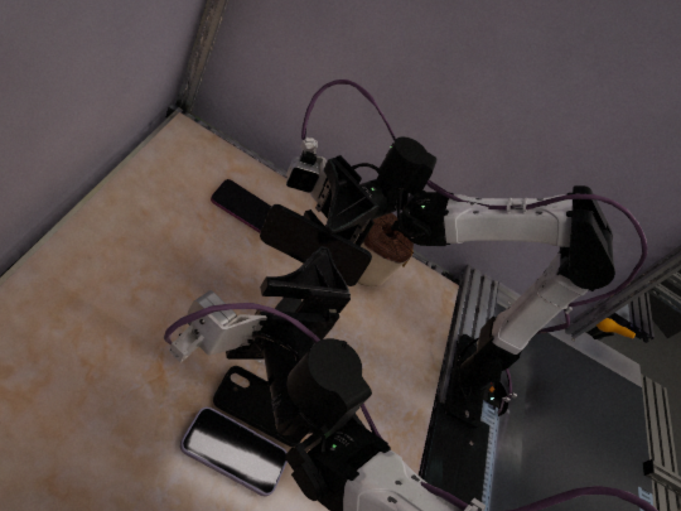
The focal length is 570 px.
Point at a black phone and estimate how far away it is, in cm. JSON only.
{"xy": [254, 462], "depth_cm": 82.7}
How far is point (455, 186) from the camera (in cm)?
121.0
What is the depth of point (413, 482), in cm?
52.7
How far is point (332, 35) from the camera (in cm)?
105.7
